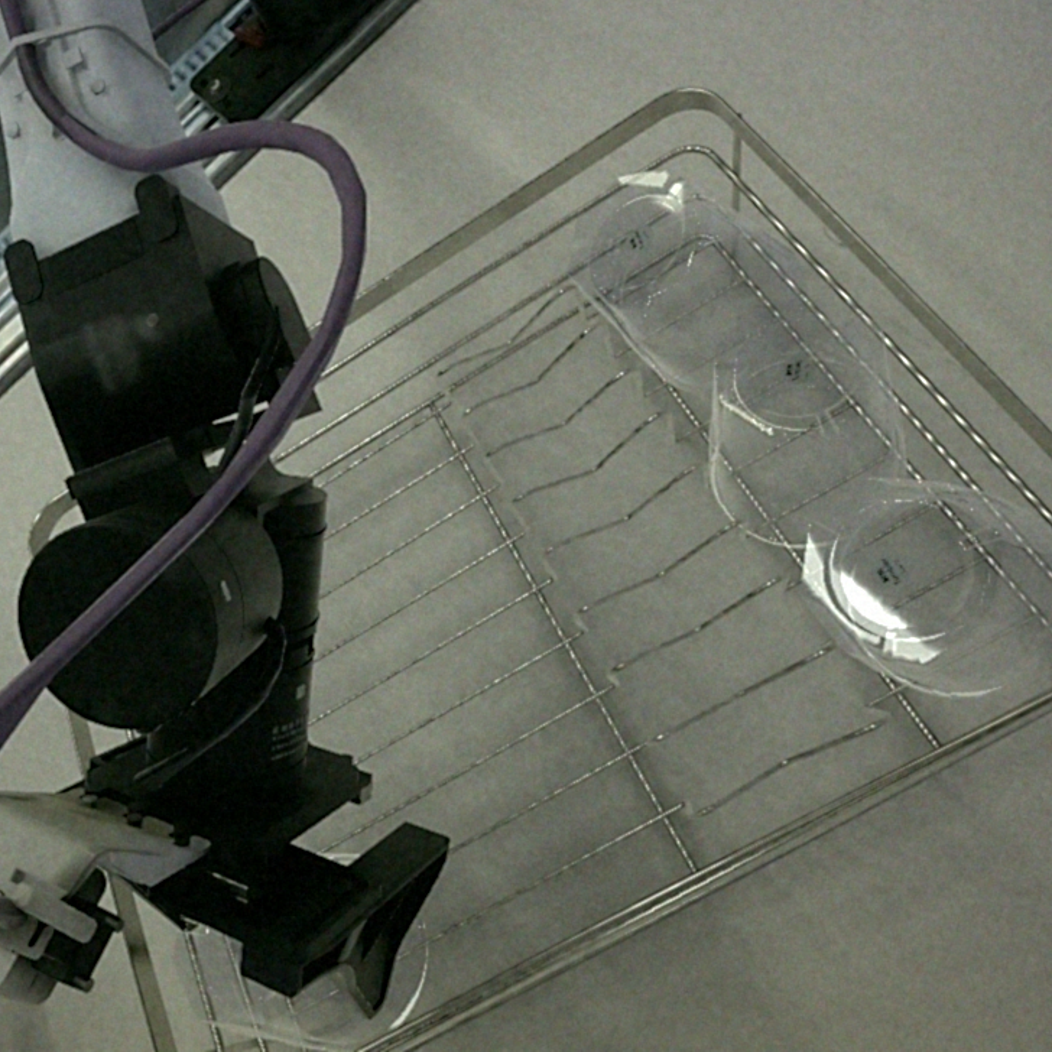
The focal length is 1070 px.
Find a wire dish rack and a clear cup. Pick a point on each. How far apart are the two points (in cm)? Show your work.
Wire dish rack: pixel (471, 1010), depth ≈ 37.8 cm
Clear cup: pixel (681, 311), depth ≈ 45.2 cm
Difference in the image plane ≈ 27.8 cm
Depth difference = 45.2 - 37.8 = 7.4 cm
Straight-line distance = √(difference in the image plane² + depth difference²) = √(27.8² + 7.4²) = 28.8 cm
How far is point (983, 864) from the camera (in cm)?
42.5
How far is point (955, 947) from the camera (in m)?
0.418
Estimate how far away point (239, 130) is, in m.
0.266
